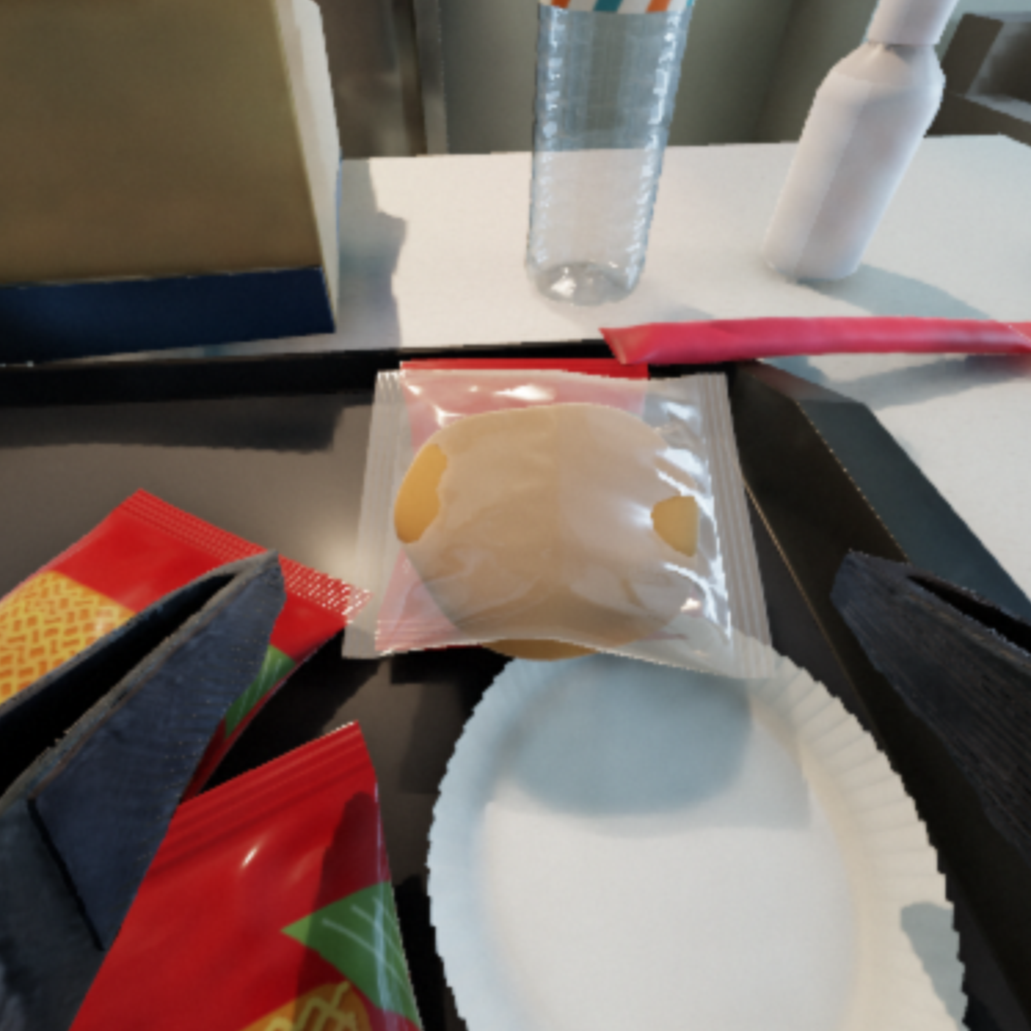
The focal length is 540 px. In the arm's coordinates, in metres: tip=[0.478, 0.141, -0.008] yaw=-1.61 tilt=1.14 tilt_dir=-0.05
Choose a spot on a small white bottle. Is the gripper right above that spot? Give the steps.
Small white bottle: pixel (864, 133)
Where the gripper would land: (540, 716)
Gap right in the image ≈ 0.165 m
Gap up in the image ≈ 0.246 m
Image right, in the arm's axes = (cos(yaw), sin(yaw)) = (cos(-1.61), sin(-1.61)) = (-0.039, -0.999)
Image up, in the arm's axes = (-sin(yaw), cos(yaw)) = (0.999, -0.039)
Move = gap right × image right + gap up × image up = 0.165 × (-0.039, -0.999) + 0.246 × (0.999, -0.039) = (0.239, -0.174) m
New position = tip + move = (0.478, 0.141) + (0.239, -0.174) = (0.717, -0.033) m
Length of the move = √(0.239² + (-0.174)²) = 0.296 m
Lined up (within 0.02 m)? 0.296 ≥ 0.02, so no
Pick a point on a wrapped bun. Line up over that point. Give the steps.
Wrapped bun: pixel (643, 511)
Where the gripper would land: (540, 716)
Gap right in the image ≈ 0.022 m
Gap up in the image ≈ 0.027 m
Image right, in the arm's axes = (cos(yaw), sin(yaw)) = (cos(-1.61), sin(-1.61)) = (-0.039, -0.999)
Image up, in the arm's axes = (-sin(yaw), cos(yaw)) = (0.999, -0.039)
Move = gap right × image right + gap up × image up = 0.022 × (-0.039, -0.999) + 0.027 × (0.999, -0.039) = (0.026, -0.023) m
New position = tip + move = (0.478, 0.141) + (0.026, -0.023) = (0.504, 0.118) m
Length of the move = √(0.026² + (-0.023)²) = 0.035 m
Lined up before moving (within 0.02 m)? 0.035 ≥ 0.02, so no
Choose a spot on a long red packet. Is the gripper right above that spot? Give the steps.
Long red packet: pixel (902, 332)
Where the gripper would land: (540, 716)
Gap right in the image ≈ 0.165 m
Gap up in the image ≈ 0.154 m
Image right, in the arm's axes = (cos(yaw), sin(yaw)) = (cos(-1.61), sin(-1.61)) = (-0.039, -0.999)
Image up, in the arm's axes = (-sin(yaw), cos(yaw)) = (0.999, -0.039)
Move = gap right × image right + gap up × image up = 0.165 × (-0.039, -0.999) + 0.154 × (0.999, -0.039) = (0.147, -0.171) m
New position = tip + move = (0.478, 0.141) + (0.147, -0.171) = (0.625, -0.030) m
Length of the move = √(0.147² + (-0.171)²) = 0.225 m
Lined up (within 0.02 m)? 0.225 ≥ 0.02, so no
